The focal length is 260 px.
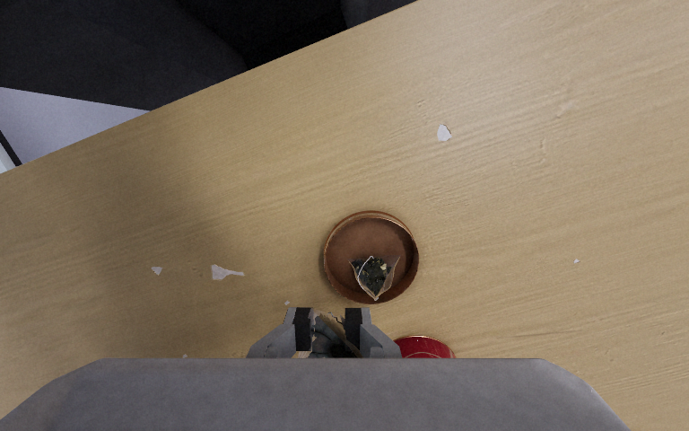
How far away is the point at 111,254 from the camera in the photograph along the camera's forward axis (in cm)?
26.4

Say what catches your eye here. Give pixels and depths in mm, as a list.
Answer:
- tea bag (382, 274): 237 mm

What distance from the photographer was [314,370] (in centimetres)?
10.0

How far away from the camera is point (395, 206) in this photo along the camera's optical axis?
0.25 meters

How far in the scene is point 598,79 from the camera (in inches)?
8.66

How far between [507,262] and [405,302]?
110 millimetres

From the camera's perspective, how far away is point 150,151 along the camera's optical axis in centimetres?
23.6

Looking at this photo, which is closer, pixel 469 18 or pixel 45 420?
pixel 45 420

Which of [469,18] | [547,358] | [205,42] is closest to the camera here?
[469,18]

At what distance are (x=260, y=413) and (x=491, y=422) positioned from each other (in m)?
0.07

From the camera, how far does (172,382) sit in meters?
0.10

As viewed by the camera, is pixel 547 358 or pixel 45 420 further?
pixel 547 358

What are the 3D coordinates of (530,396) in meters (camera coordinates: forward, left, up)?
(0.090, -0.064, -0.062)

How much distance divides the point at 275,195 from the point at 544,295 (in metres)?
0.29

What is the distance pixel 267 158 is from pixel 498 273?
10.02 inches

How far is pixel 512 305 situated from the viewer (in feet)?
0.91

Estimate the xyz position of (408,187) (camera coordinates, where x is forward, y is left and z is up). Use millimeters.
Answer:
(245, -60, 26)

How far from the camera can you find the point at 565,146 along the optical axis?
23.5 centimetres
